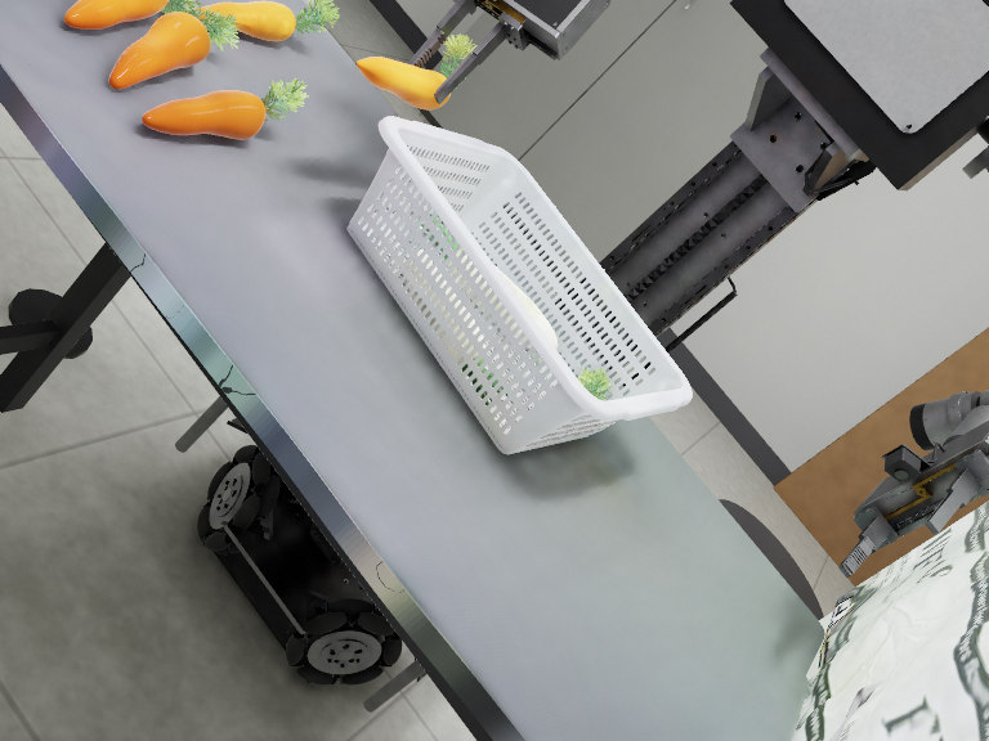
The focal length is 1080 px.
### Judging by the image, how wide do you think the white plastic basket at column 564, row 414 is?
roughly 33.1 cm

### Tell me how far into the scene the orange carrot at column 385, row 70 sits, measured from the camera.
roughly 93.9 cm

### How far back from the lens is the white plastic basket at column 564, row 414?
roughly 89.1 cm

